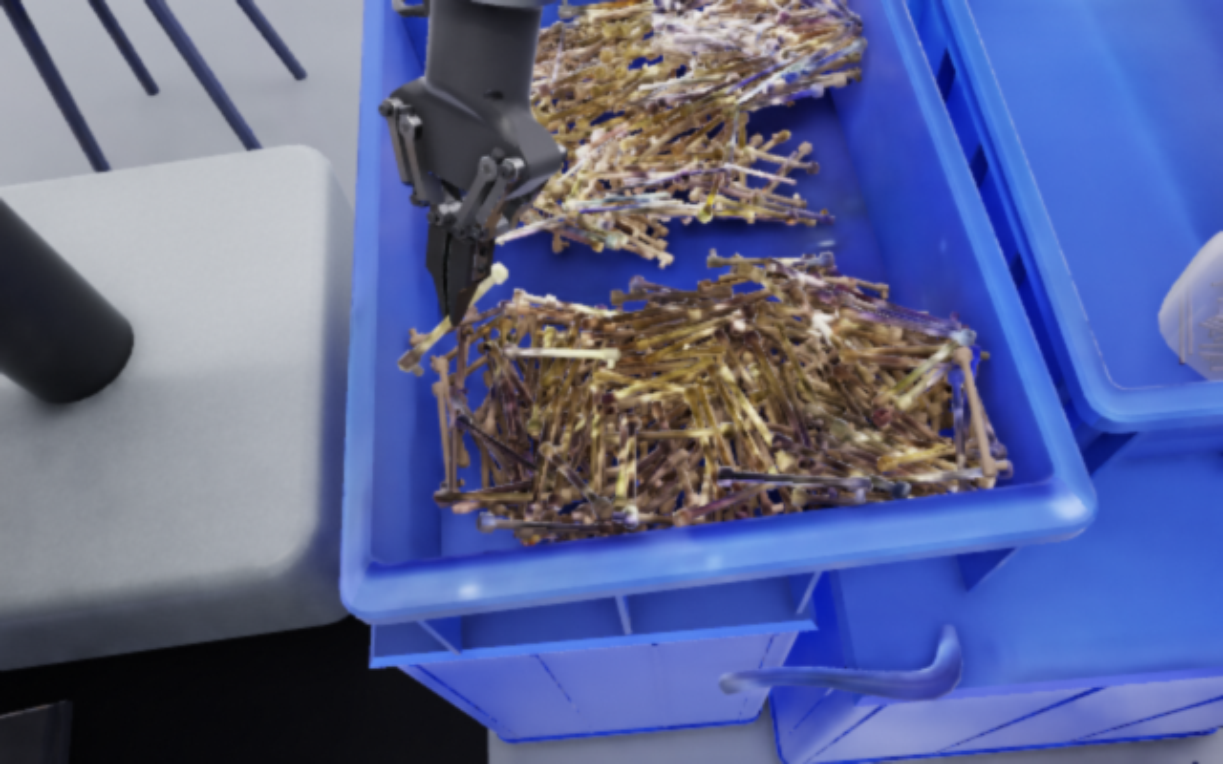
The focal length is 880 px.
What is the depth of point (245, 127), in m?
1.34
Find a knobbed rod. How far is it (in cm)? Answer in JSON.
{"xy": [610, 358], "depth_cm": 58.5}
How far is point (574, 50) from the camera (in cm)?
72.0
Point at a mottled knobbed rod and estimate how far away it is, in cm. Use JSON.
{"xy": [631, 430], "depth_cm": 51.5}
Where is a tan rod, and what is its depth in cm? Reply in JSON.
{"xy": [960, 358], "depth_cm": 53.6}
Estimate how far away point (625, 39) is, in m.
0.75
